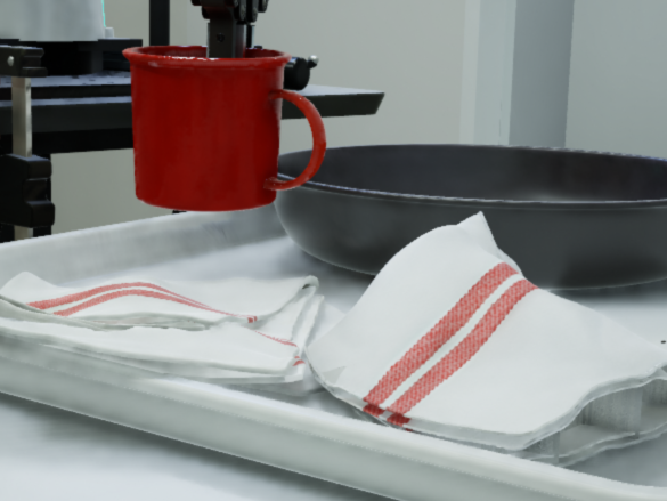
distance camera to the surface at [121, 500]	43.9 centimetres
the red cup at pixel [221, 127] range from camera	68.4 centimetres
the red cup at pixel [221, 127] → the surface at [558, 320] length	26.0 centimetres
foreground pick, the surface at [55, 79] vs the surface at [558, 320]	The surface at [558, 320]
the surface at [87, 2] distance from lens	110.7 centimetres
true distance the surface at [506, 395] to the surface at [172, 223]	40.6 centimetres
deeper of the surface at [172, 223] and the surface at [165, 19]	The surface at [165, 19]
